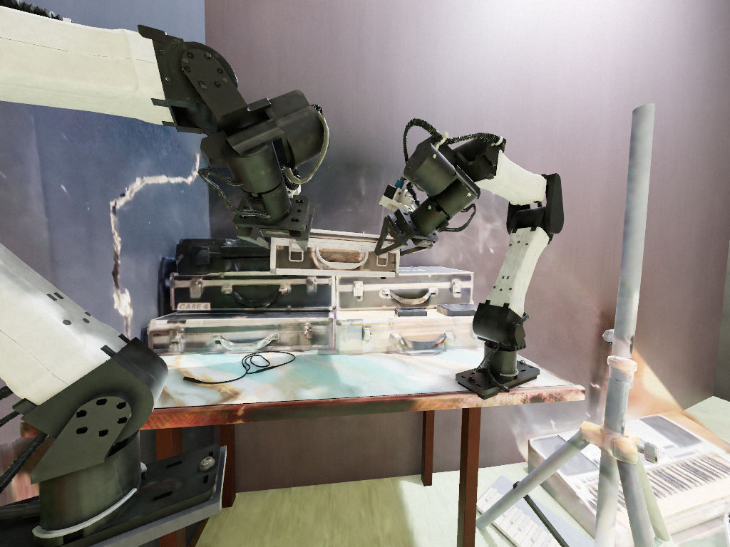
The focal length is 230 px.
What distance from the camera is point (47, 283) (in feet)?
0.679

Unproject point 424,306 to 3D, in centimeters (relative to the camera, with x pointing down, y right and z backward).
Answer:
(11.2, 20.1, -77.9)

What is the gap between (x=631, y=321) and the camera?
0.556 m

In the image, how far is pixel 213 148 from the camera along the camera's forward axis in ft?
0.804

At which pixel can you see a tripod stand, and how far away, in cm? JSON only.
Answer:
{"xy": [626, 446], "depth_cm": 53.9}

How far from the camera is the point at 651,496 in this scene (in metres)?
0.615

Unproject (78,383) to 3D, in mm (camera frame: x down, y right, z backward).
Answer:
(91, -237, -191)

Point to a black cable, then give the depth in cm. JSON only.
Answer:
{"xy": [197, 381], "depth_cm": 47.4}

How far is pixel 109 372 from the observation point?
20.0 cm

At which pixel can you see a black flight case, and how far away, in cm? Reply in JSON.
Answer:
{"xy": [316, 295], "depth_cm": 73.4}

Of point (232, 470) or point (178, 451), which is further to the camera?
point (232, 470)

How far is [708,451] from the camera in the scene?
3.665 ft

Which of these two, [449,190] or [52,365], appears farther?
[449,190]

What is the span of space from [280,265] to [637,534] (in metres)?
0.942

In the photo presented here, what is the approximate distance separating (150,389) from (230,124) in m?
0.280

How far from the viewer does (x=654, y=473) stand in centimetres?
100.6

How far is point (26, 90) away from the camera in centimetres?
18.4

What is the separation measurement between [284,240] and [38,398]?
311 millimetres

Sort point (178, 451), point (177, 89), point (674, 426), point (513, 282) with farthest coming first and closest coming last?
1. point (674, 426)
2. point (178, 451)
3. point (513, 282)
4. point (177, 89)

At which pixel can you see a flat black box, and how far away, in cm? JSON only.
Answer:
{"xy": [458, 312], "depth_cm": 68.1}

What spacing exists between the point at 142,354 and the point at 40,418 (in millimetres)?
71
